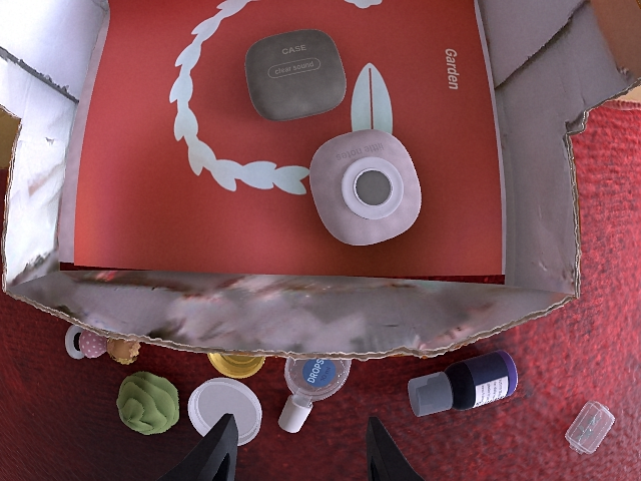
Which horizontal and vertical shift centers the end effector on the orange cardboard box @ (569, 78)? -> 0.118m to the right, then 0.133m up
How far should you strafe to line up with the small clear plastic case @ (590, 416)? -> 0.200m to the right
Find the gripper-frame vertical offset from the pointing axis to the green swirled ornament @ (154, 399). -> 0.030m down
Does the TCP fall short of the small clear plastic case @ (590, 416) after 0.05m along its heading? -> No
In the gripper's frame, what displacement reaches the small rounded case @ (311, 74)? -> 0.003m to the right, then 0.125m up, then 0.090m forward
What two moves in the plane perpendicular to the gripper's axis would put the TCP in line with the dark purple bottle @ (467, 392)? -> 0.082m to the right, then 0.019m down
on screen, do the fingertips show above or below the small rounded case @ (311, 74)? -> Below
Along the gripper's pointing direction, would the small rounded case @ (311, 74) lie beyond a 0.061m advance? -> Yes
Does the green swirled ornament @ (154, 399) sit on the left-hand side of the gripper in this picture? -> Yes
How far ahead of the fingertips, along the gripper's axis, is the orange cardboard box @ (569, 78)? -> 0.049m
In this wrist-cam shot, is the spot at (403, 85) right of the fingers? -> Yes
